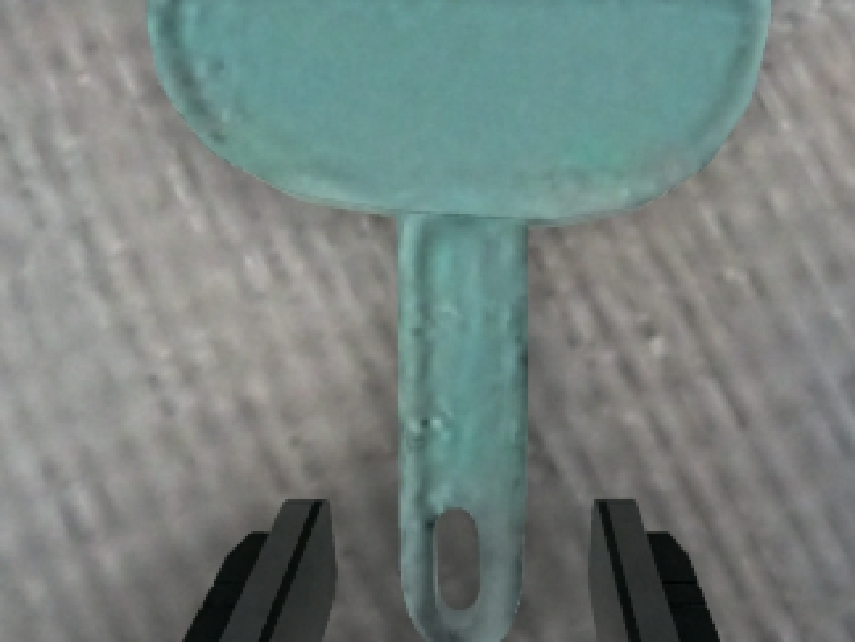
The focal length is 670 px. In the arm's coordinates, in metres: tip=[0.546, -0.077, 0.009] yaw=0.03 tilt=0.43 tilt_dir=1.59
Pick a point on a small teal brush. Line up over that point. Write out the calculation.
Small teal brush: pixel (592, 64)
Where the gripper would land: (464, 526)
Offset right in the image ≈ 0.025 m
Offset up in the image ≈ 0.089 m
Image right, in the arm's axes = (cos(yaw), sin(yaw)) = (cos(0.03), sin(0.03)) = (1.000, 0.030)
Image up, in the arm's axes = (-sin(yaw), cos(yaw)) = (-0.030, 1.000)
Move = offset right × image right + offset up × image up = 0.025 × (1.000, 0.030) + 0.089 × (-0.030, 1.000) = (0.022, 0.090) m
Target = tip + move = (0.546, -0.077) + (0.022, 0.090) = (0.568, 0.013) m
Distance to move = √(0.022² + 0.090²) = 0.093 m
Lined up before moving (within 0.02 m)? 0.093 ≥ 0.02, so no
